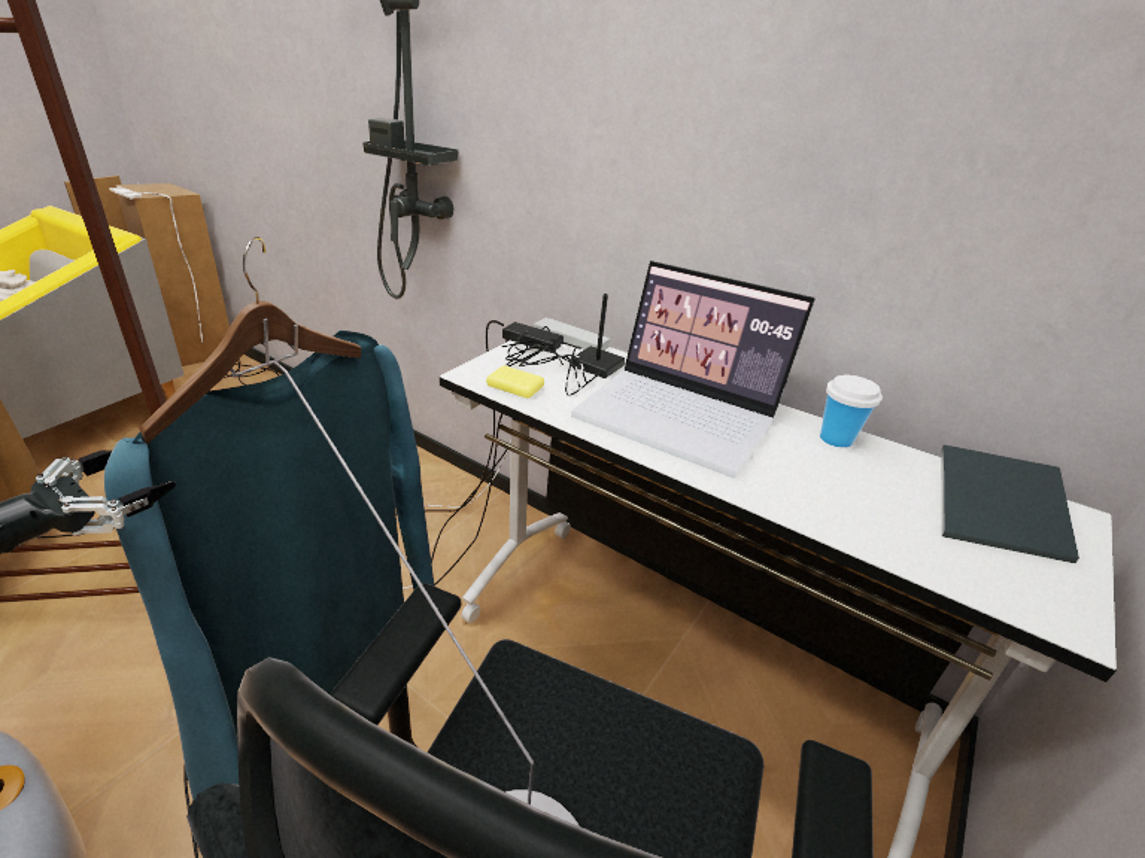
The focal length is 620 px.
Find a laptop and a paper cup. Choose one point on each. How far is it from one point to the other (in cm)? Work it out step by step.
Laptop: at (677, 335), depth ~ 133.7 cm
Paper cup: at (843, 417), depth ~ 117.0 cm
Difference across the image ~ 31.9 cm
Depth difference = 133.7 - 117.0 = 16.7 cm
Distance = sqrt(difference across the image**2 + depth difference**2) = sqrt(31.9**2 + 16.7**2) = 36.0 cm
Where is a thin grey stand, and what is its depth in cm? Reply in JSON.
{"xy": [544, 806], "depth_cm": 89.5}
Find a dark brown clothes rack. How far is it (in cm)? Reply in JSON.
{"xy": [64, 125], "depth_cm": 125.1}
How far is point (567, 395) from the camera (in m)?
1.345
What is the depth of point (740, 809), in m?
0.907
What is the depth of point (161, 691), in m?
1.569
